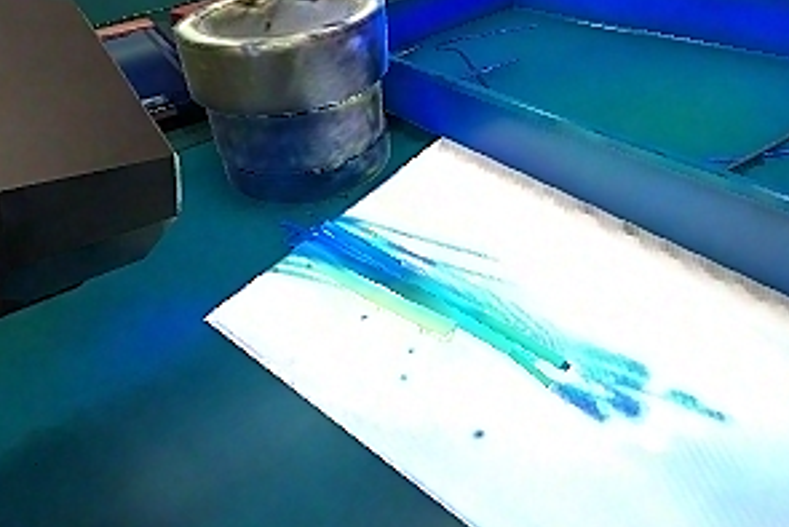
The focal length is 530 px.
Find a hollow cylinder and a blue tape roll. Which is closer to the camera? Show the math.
Hollow cylinder: at (215, 46), depth ≈ 24.0 cm
Blue tape roll: at (295, 153), depth ≈ 26.5 cm
Depths: 24.0 < 26.5
Closer to the camera: hollow cylinder
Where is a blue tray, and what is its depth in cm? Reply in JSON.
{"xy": [597, 89], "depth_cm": 34.9}
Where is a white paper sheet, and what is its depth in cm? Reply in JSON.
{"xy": [766, 485], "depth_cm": 14.5}
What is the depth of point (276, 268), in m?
0.242
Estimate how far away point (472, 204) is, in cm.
26.5
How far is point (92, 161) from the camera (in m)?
0.094
